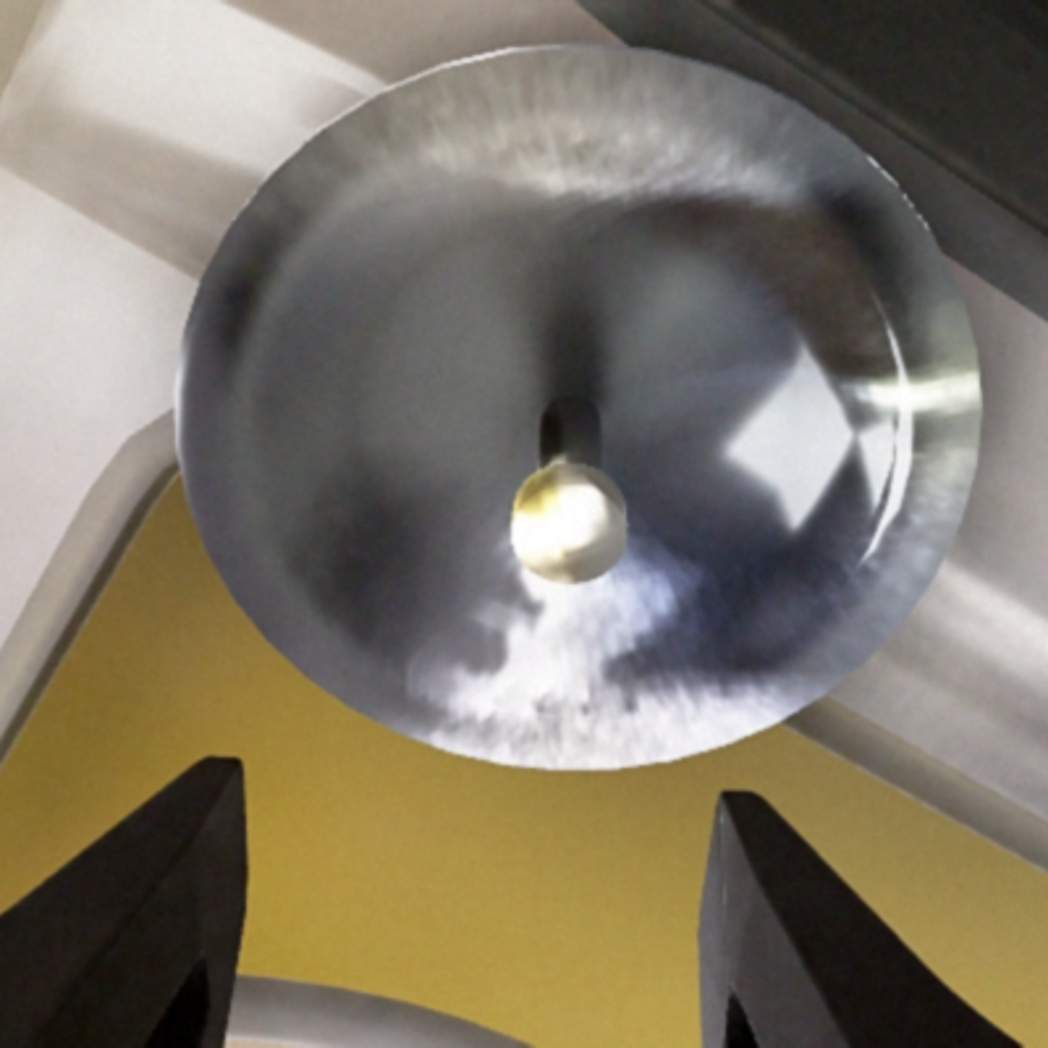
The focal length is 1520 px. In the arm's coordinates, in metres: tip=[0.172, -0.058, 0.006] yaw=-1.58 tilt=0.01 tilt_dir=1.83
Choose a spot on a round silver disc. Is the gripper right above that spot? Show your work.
Round silver disc: at (685, 373)
Going straight down, the gripper lands at: (504, 525)
Offset right in the image ~ 0.017 m
Offset up in the image ~ 0.018 m
Image right, in the arm's axes = (cos(yaw), sin(yaw)) = (cos(-1.58), sin(-1.58)) = (-0.009, -1.000)
Image up, in the arm's axes = (-sin(yaw), cos(yaw)) = (1.000, -0.009)
Move = offset right * image right + offset up * image up = 0.017 * (-0.009, -1.000) + 0.018 * (1.000, -0.009) = (0.018, -0.017) m
Target = tip + move = (0.172, -0.058) + (0.018, -0.017) = (0.190, -0.075) m
Distance to move = sqrt(0.018**2 + (-0.017)**2) = 0.025 m
Lined up (within 0.02 m)? 0.025 >= 0.02, so no
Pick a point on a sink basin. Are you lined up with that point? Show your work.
Sink basin: at (90, 556)
Going straight down, the gripper lands at: (504, 525)
Offset right in the image ~ -0.046 m
Offset up in the image ~ -0.010 m
Image right, in the arm's axes = (cos(yaw), sin(yaw)) = (cos(-1.58), sin(-1.58)) = (-0.009, -1.000)
Image up, in the arm's axes = (-sin(yaw), cos(yaw)) = (1.000, -0.009)
Move = offset right * image right + offset up * image up = -0.046 * (-0.009, -1.000) + (-0.010) * (1.000, -0.009) = (-0.010, 0.046) m
Target = tip + move = (0.172, -0.058) + (-0.010, 0.046) = (0.162, -0.012) m
Distance to move = sqrt((-0.010)**2 + 0.046**2) = 0.047 m
Lined up (within 0.02 m)? 0.047 >= 0.02, so no
